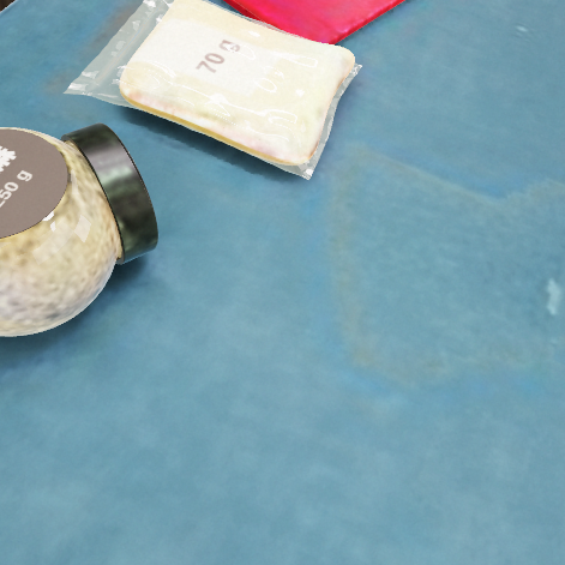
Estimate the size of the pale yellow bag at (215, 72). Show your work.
Physical size ≈ 15.4 cm
Edges: (112, 36), (334, 114)
Size in the image = √((334 - 112)² + (114 - 36)²) = 235 px
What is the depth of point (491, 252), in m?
0.387
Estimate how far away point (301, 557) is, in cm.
28.4
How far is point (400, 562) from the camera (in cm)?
28.7
